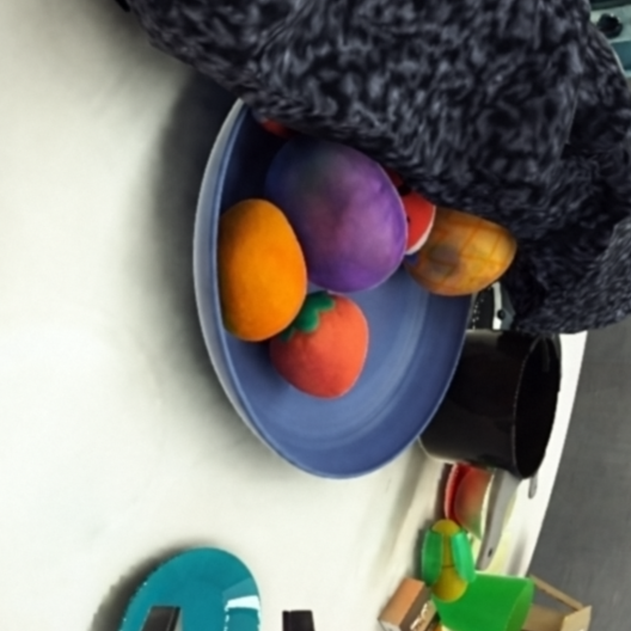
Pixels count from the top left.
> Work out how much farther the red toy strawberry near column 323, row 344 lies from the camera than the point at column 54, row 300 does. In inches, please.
2.0 inches
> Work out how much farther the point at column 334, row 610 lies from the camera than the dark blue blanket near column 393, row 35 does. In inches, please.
6.3 inches
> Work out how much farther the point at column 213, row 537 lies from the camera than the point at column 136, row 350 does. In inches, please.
1.7 inches
